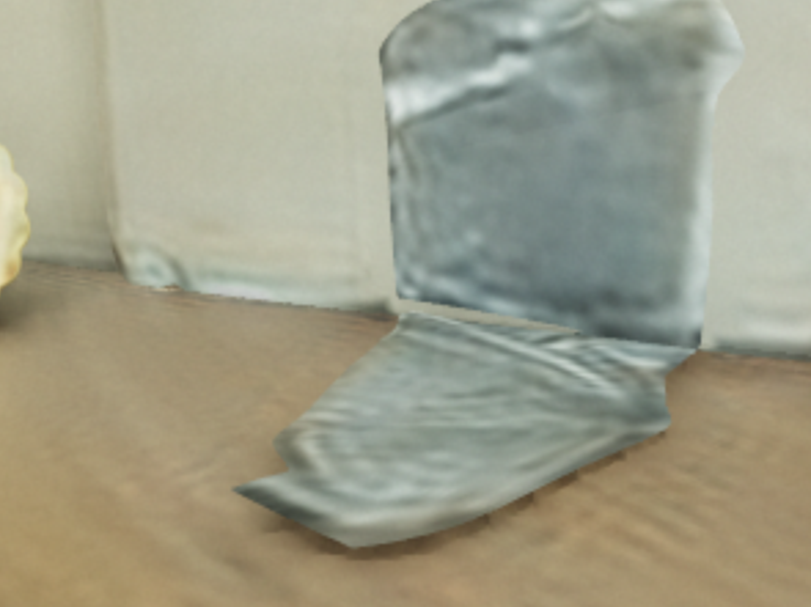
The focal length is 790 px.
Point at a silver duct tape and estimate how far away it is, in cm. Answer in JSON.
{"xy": [584, 190], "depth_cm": 10.6}
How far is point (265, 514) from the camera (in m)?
0.067
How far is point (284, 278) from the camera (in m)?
0.135
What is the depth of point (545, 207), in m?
0.110
